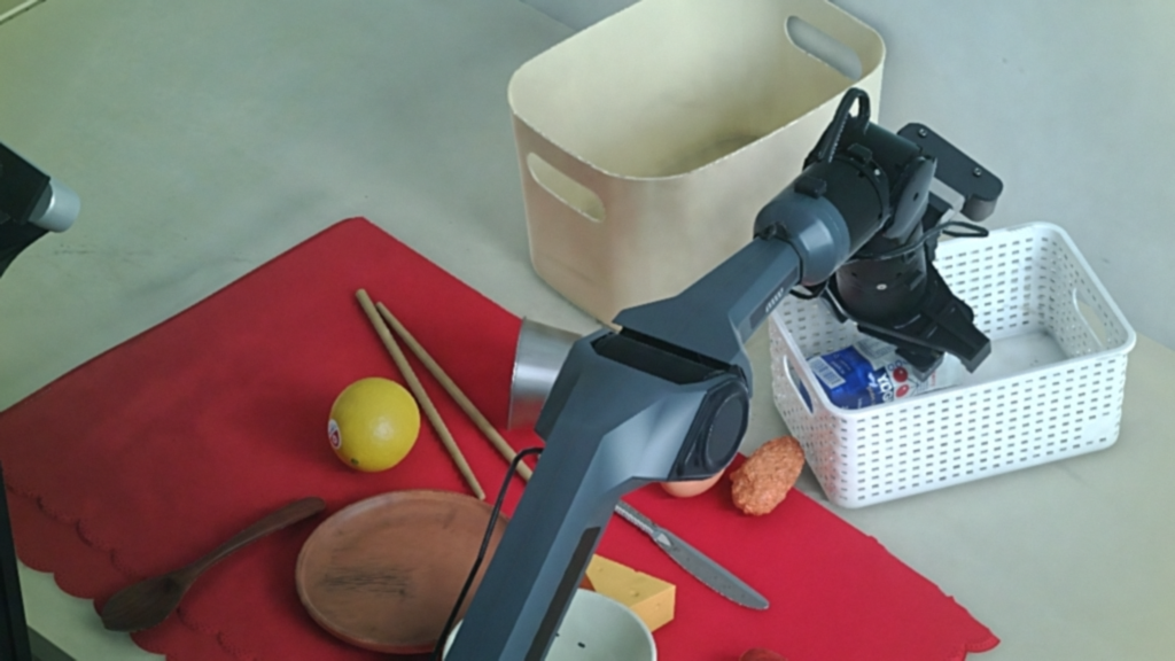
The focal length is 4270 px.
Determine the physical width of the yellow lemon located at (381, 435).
0.06m
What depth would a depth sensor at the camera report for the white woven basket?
2.74m
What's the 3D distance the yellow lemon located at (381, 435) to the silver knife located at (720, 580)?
0.24m
